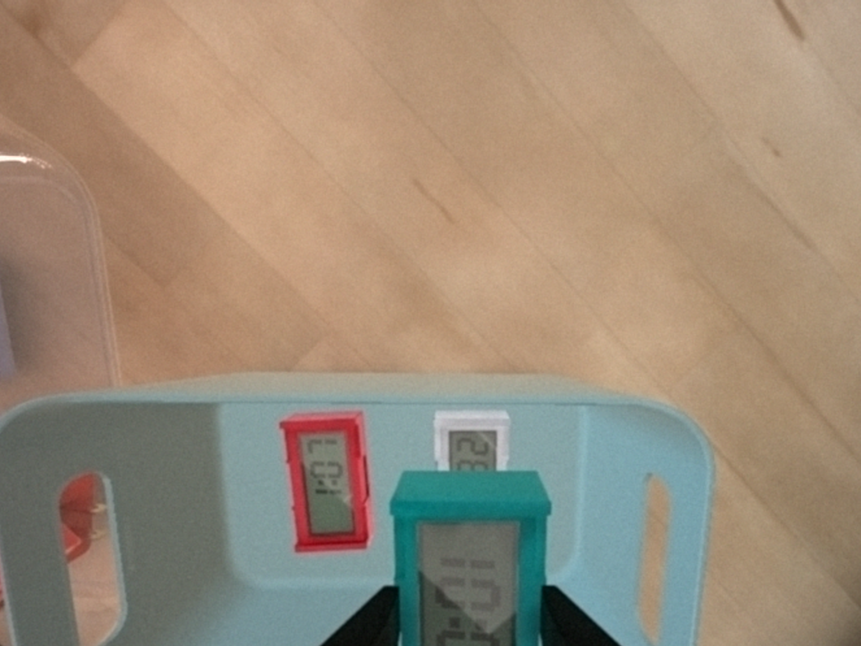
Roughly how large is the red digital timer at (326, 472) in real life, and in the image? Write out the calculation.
True span ≈ 6.4 cm
Edges: (321, 412), (333, 551)
Apparent span = sqrt((333 - 321)^2 + (551 - 412)^2) = 140 px
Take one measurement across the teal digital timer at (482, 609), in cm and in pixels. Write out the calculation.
True span ≈ 3.1 cm
Edges: (400, 609), (540, 609)
Apparent span = 540 - 400 = 140 px
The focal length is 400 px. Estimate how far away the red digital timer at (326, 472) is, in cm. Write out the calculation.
Distance = focal length * true span / apparent span = 400 * 6.4 / 140 = 18.3 cm
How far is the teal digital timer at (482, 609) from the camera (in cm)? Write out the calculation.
Distance = focal length * true span / apparent span = 400 * 3.1 / 140 = 8.9 cm
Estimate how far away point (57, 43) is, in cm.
16.8
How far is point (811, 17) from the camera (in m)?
0.173
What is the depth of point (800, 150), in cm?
18.1
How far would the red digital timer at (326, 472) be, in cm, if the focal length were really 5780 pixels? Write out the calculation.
Distance = focal length * true span / apparent span = 5780 * 6.4 / 140 = 264.2 cm
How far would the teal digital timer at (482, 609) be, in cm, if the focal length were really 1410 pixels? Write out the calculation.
Distance = focal length * true span / apparent span = 1410 * 3.1 / 140 = 31.2 cm
